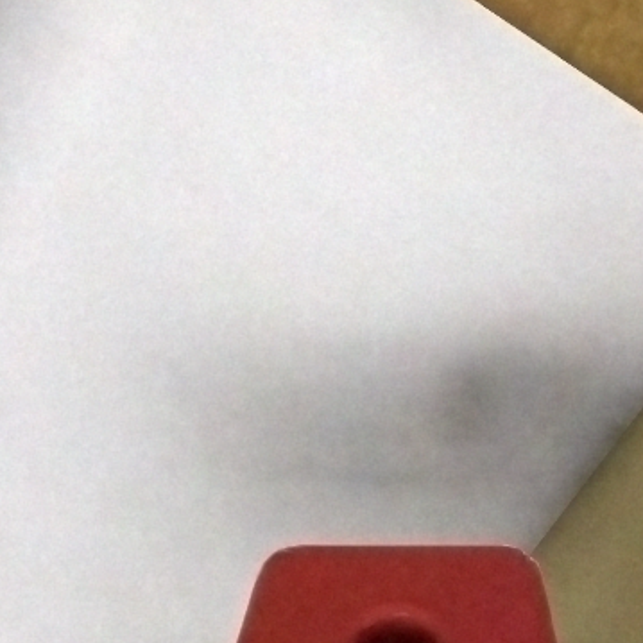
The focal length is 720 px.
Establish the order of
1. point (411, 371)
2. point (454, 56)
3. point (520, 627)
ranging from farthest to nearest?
point (411, 371)
point (454, 56)
point (520, 627)

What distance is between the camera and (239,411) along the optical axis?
0.194 m

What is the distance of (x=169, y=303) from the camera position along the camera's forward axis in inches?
7.32

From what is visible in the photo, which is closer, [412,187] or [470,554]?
[470,554]

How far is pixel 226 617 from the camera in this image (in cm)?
21.7

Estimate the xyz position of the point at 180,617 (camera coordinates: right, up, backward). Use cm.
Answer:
(-4.0, -8.6, -21.9)

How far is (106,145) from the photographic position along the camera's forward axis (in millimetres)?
174

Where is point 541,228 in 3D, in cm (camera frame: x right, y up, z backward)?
(5.4, 2.3, -17.0)

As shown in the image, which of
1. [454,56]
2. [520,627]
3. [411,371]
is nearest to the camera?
[520,627]

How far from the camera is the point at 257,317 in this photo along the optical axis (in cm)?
18.5

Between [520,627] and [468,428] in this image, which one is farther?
[468,428]

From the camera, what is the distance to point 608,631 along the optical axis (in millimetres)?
154

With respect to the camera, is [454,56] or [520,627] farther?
[454,56]

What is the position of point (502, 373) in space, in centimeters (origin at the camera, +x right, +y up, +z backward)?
(4.8, -1.4, -18.4)

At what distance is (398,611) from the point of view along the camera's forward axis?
0.250 ft

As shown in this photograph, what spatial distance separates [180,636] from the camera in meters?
0.221

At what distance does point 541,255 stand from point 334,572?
114 mm

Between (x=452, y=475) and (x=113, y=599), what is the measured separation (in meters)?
0.105

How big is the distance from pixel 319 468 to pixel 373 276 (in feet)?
0.185

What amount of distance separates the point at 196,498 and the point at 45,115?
10.5cm

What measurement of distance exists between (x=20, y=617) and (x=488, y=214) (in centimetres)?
17.7

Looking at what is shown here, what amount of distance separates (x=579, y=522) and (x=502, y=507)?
22 millimetres

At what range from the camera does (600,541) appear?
172 millimetres
